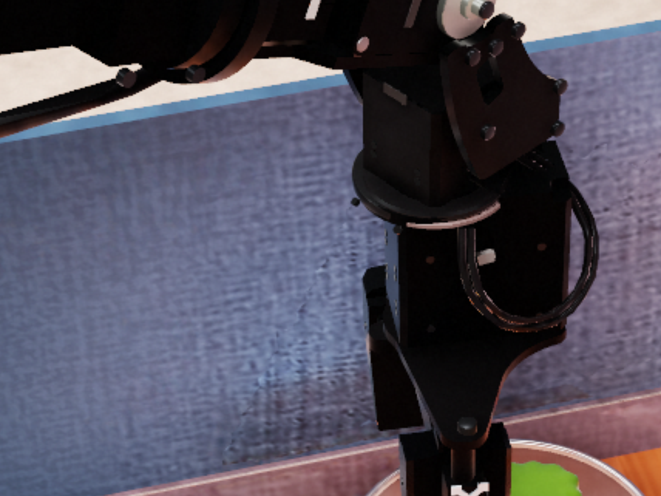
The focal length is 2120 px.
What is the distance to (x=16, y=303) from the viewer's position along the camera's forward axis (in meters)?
0.643

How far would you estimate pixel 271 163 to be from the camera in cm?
63.1

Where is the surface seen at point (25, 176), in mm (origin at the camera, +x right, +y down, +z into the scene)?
(-88, -21, 615)

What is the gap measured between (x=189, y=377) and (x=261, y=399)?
2.7cm

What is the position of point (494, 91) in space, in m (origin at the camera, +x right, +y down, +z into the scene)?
(0.041, -0.039, 0.527)

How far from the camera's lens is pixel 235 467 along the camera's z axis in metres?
0.703

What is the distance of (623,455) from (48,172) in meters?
0.238

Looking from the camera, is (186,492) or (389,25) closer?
(389,25)

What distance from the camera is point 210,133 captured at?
62.0 centimetres

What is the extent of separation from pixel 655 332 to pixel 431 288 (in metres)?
0.164

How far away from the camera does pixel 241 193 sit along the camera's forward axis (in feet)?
2.085

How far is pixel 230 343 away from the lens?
67.0 centimetres

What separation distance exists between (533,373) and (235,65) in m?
0.281

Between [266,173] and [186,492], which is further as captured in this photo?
[186,492]

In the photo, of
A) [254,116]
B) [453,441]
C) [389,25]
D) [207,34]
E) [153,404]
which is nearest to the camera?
[207,34]

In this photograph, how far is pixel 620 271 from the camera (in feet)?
2.253

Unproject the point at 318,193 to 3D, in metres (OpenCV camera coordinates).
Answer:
(-0.004, -0.016, 0.642)

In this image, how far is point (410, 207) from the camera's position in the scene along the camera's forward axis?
547 mm

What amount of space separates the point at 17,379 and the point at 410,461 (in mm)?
152

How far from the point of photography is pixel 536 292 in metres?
0.571

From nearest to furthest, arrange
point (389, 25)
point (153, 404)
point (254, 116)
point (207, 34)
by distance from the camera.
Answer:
point (207, 34)
point (389, 25)
point (254, 116)
point (153, 404)

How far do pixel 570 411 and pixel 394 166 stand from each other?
19.4cm

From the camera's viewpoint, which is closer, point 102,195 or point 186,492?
point 102,195
